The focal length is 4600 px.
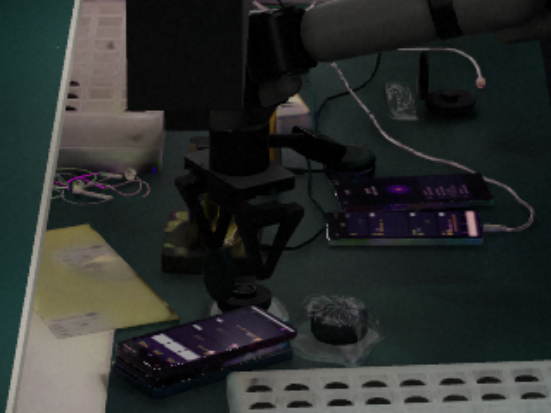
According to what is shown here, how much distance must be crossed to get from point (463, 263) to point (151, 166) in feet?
1.28

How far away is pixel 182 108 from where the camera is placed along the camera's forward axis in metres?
2.77

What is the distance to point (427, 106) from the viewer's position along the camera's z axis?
4968 mm

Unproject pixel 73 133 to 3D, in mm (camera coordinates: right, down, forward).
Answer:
(-211, -76, 4806)

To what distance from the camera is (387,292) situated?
4546 millimetres

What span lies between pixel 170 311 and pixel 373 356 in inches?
8.60

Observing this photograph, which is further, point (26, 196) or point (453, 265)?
point (453, 265)

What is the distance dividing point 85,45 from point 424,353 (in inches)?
29.64

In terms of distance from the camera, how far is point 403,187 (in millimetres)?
4765

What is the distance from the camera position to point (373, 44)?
420.4 cm

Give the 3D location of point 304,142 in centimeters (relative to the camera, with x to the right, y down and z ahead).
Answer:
(2.8, -6.1, 437.4)

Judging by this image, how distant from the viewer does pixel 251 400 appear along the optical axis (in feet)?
14.03

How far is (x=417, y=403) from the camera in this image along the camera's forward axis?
13.980 feet

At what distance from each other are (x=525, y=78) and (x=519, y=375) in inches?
31.55

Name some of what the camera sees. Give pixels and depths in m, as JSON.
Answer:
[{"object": "smartphone", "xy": [353, 196], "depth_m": 4.741}]

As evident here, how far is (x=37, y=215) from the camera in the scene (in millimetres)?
3405
